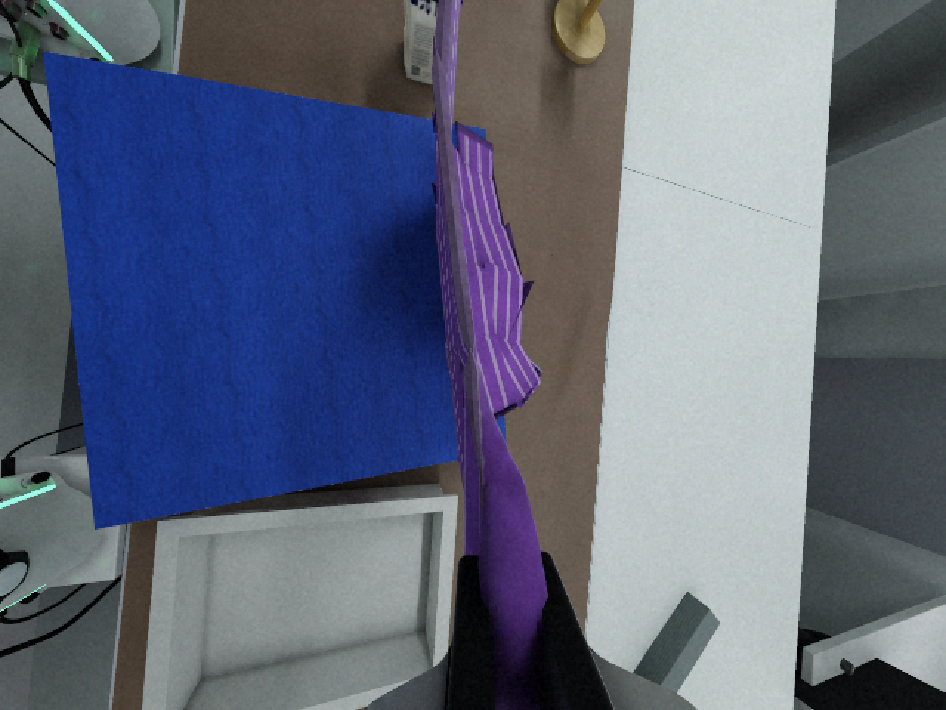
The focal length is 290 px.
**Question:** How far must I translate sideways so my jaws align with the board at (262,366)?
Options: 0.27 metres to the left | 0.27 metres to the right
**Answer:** 0.27 metres to the left

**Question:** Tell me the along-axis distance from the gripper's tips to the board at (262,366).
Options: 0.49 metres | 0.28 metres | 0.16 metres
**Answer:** 0.28 metres

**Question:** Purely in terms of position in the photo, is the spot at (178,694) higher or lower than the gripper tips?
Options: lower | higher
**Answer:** lower

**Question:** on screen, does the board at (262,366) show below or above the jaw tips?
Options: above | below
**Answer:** above

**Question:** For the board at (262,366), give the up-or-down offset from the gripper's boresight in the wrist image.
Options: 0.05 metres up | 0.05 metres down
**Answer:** 0.05 metres up

